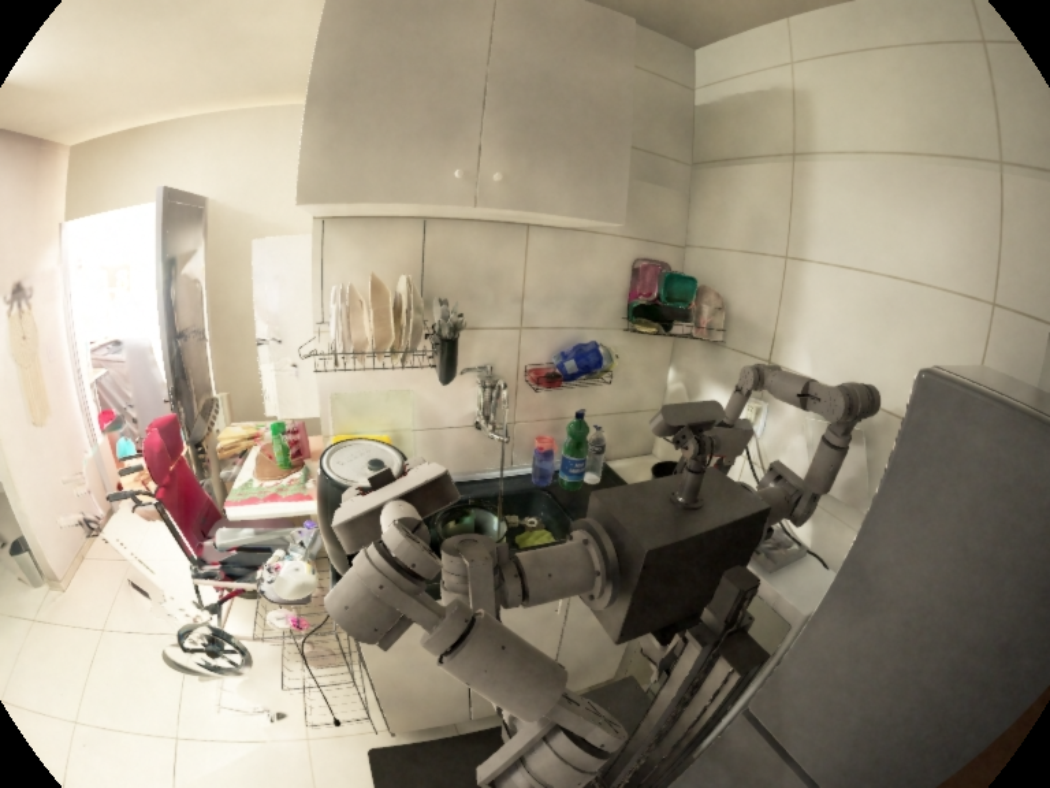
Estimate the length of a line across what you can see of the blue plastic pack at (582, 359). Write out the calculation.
Actual size ≈ 14.8 cm
Edge pixels: (558, 370), (600, 351)
Size in pixels = √((600 − 558)² + (370 − 351)²) = 46 px
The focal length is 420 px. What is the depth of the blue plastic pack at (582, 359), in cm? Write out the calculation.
Depth = focal length × actual size / size in pixels = 420 × 14.8 / 46 = 135.1 cm
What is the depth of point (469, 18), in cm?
65.9
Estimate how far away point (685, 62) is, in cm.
118.8
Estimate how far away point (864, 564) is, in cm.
31.3
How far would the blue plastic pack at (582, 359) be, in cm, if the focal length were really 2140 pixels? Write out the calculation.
Depth = focal length × actual size / size in pixels = 2140 × 14.8 / 46 = 688.5 cm
